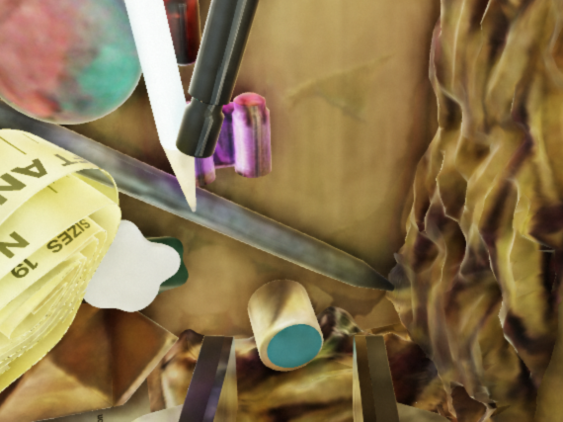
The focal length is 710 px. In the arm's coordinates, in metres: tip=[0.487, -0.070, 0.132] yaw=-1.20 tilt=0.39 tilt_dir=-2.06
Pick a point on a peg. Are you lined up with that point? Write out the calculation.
Peg: pixel (282, 339)
Where the gripper would land: (264, 272)
Offset right in the image ≈ 0.000 m
Offset up in the image ≈ -0.008 m
Image right, in the arm's axes = (cos(yaw), sin(yaw)) = (cos(-1.20), sin(-1.20)) = (0.362, -0.932)
Image up, in the arm's axes = (-sin(yaw), cos(yaw)) = (0.932, 0.362)
Move = offset right * image right + offset up * image up = 0.000 * (0.362, -0.932) + (-0.008) * (0.932, 0.362) = (-0.007, -0.003) m
Target = tip + move = (0.487, -0.070) + (-0.007, -0.003) = (0.480, -0.073) m
Length of the move = sqrt((-0.007)^2 + (-0.003)^2) = 0.008 m
Lined up (within 0.02 m)? 0.008 < 0.02, so yes
